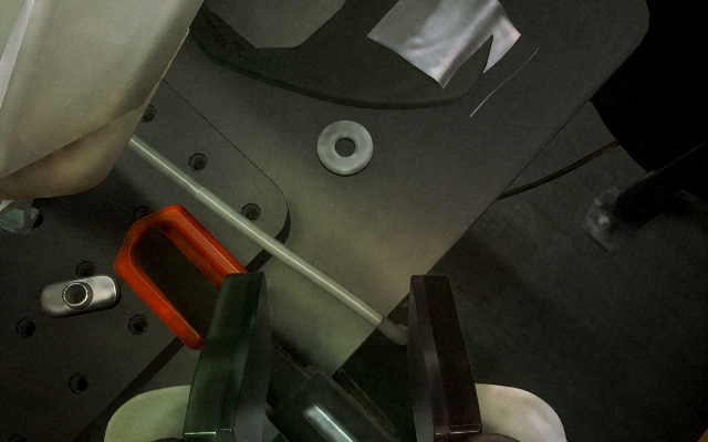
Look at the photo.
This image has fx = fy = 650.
Operator: Relative to where the hand is now, is the point at (472, 107) left or right?
Robot: Right
Operator: Is the point at (591, 23) located at the right of the gripper, in this picture? Answer yes or no.
Robot: Yes
Operator: Does the ray from the fingers go within 5 cm of the point at (575, 9)? Answer yes or no.
Robot: No
Operator: what is distance of the washer to the camera
Robot: Roughly 22.9 cm
Operator: Looking at this frame, should the TCP go left to align with the rail nut? Answer yes or no.
Robot: Yes
Operator: fingertips to the rail nut, forward component along the approach axis only?
Robot: Roughly 6.7 cm
Operator: Ignoring left-right and up-down, how far ahead of the fingers along the approach axis is the point at (472, 107)?
Robot: Roughly 12.6 cm
Operator: How much does the wrist need to advance for the fingertips to be even with the point at (575, 9)?
Robot: Roughly 15.3 cm
